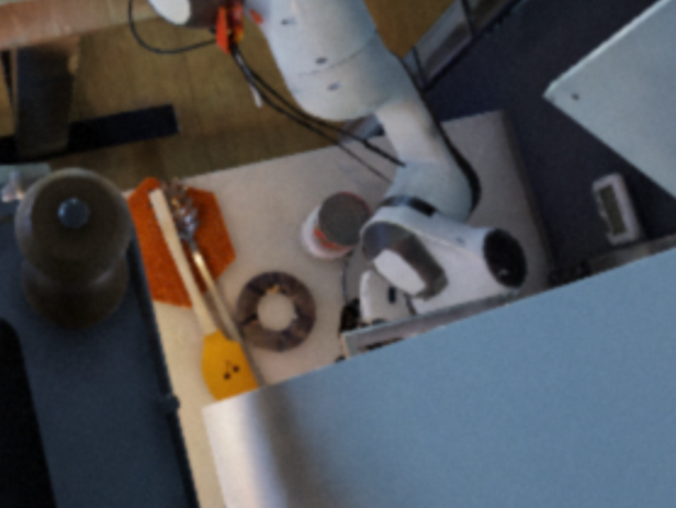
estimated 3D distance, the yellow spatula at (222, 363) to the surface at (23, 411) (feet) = 2.8
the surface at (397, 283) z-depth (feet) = 4.2
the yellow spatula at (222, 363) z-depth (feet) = 4.9
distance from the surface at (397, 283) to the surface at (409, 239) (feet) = 0.2
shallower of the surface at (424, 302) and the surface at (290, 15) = surface at (290, 15)
